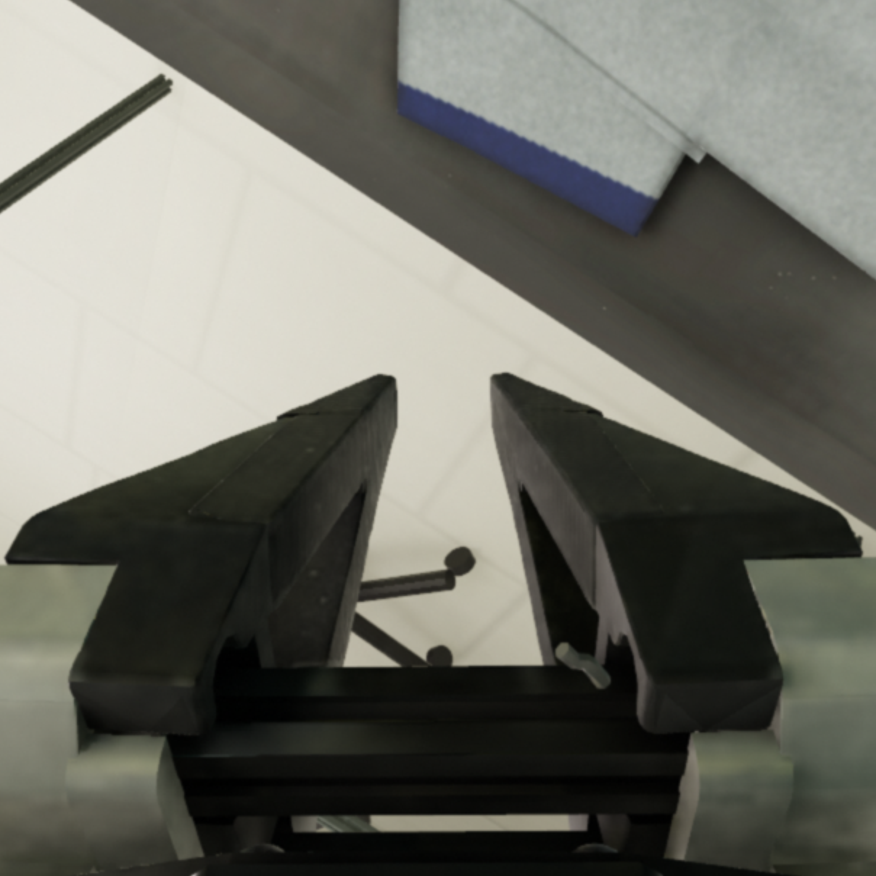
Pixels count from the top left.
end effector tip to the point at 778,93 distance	20.3 cm
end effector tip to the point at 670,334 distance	25.7 cm
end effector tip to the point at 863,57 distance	20.4 cm
